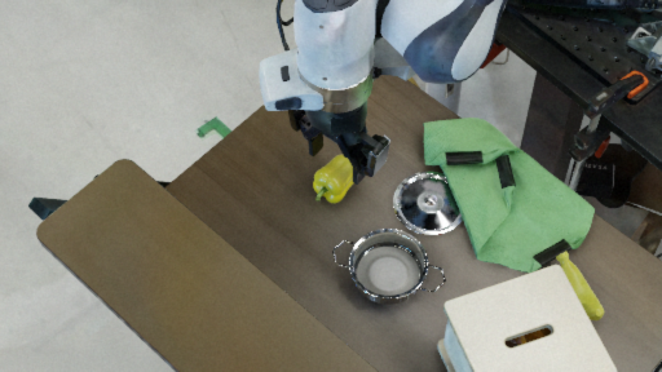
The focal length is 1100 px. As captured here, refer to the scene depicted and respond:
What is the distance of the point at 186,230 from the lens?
129.3 centimetres

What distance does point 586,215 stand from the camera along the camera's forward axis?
1.437 m

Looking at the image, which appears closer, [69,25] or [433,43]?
[433,43]

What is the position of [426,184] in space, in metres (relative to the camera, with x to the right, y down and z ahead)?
(0.127, -0.003, 1.468)

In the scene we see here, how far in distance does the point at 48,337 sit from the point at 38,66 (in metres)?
0.682

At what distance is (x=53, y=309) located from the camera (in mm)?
2165

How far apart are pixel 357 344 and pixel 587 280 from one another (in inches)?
11.99

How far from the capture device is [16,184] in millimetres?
2325

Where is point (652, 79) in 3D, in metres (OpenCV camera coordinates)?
(0.443, -0.147, 1.512)

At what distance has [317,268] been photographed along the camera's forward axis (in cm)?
140.8

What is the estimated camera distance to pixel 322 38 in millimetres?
1151

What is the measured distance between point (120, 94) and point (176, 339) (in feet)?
4.300

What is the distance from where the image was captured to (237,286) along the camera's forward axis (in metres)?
1.253

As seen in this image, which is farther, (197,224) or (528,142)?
(528,142)

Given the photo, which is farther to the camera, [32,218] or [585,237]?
[32,218]

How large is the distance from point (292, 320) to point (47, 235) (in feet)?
1.030

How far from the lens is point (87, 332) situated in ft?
7.008
